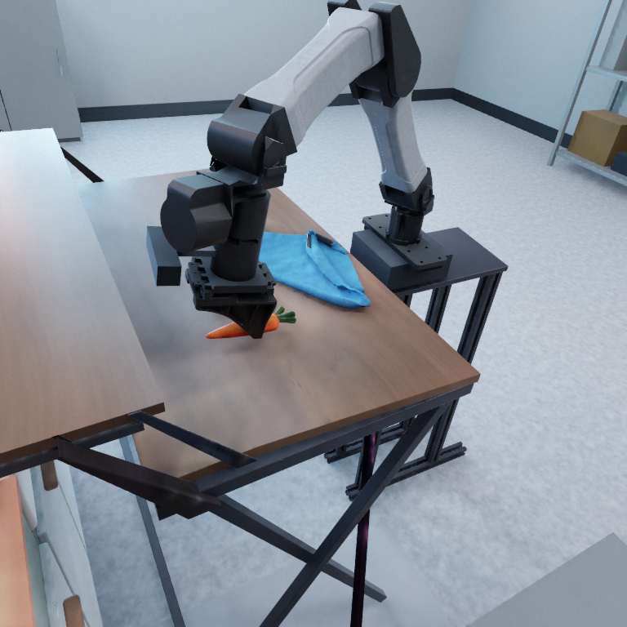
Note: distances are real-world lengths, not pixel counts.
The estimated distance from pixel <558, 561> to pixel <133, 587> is 1.024 meters.
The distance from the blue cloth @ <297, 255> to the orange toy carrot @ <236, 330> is 0.264 meters.
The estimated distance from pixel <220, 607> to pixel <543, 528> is 0.841 meters.
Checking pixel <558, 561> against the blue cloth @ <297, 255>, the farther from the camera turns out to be pixel <558, 561>.
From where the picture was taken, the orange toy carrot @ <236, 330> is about 0.674 meters away.
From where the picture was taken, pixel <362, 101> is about 0.711 meters away.
